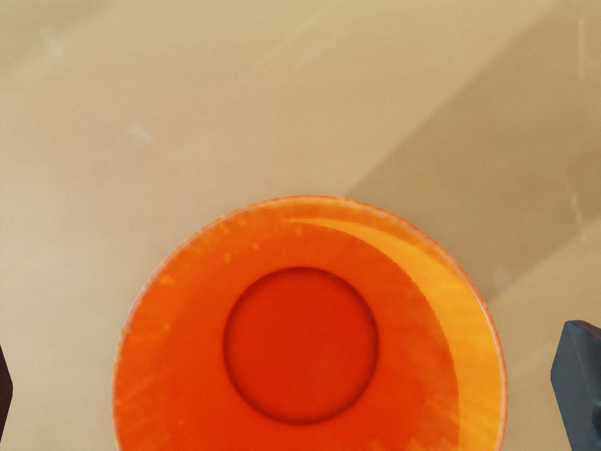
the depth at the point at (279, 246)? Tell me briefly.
Looks like 16.4 centimetres.
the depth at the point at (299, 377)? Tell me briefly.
Looks like 19.8 centimetres.
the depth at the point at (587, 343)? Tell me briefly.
Looks like 10.1 centimetres.
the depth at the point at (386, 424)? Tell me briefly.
Looks like 17.0 centimetres.
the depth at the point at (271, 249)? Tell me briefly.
Looks like 16.5 centimetres.
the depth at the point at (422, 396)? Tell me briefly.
Looks like 15.7 centimetres.
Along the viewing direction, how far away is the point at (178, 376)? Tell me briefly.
15.3 centimetres or so.
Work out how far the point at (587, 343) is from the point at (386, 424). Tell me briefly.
About 8.0 centimetres.
